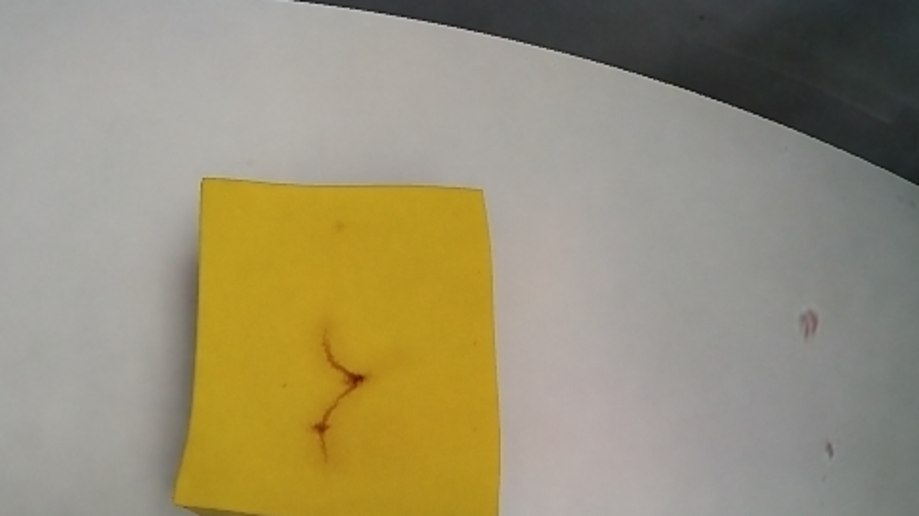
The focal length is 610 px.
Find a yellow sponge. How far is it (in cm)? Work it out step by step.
Pixel: (318, 346)
Edge pixels: (194, 349), (496, 360)
Apparent size = √((496 - 194)² + (360 - 349)²) = 302 px
Real size ≈ 9.7 cm
Depth = focal length × real size / apparent size = 610 × 9.7 / 302 = 19.6 cm
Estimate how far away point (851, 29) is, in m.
0.498
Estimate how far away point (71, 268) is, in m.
0.250
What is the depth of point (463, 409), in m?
0.189
